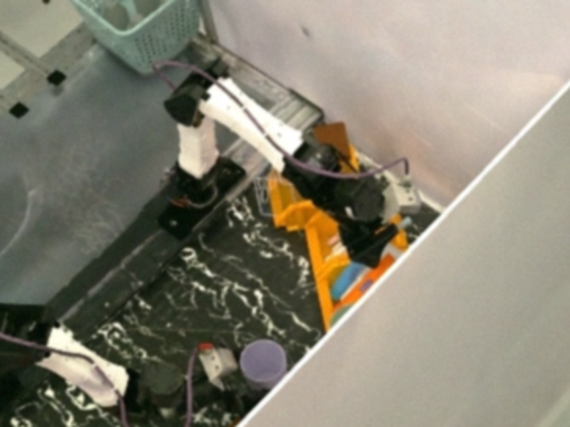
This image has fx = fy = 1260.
> How far from the camera would you say the blue toothpaste tube at <354, 273> is in feet? Format: JSON
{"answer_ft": 7.5}
> What depth does the camera see the point at <274, 258> at in feet? Format: JSON
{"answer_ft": 8.0}
> Work out how far the point at <274, 258> is from the blue toothpaste tube at <354, 273>. (in feet) Format: JSON
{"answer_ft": 0.7}
